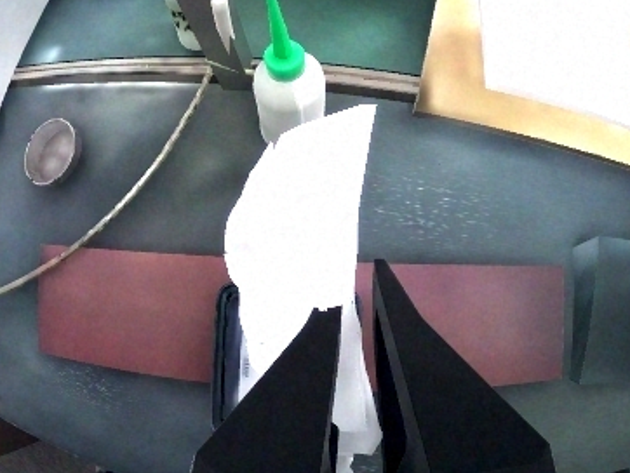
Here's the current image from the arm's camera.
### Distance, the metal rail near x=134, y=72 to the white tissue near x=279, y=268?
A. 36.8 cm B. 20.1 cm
A. 36.8 cm

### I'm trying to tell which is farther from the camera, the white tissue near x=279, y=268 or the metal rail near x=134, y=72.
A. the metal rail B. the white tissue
A. the metal rail

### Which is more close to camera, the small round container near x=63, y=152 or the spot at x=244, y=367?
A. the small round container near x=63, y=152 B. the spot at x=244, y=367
B. the spot at x=244, y=367

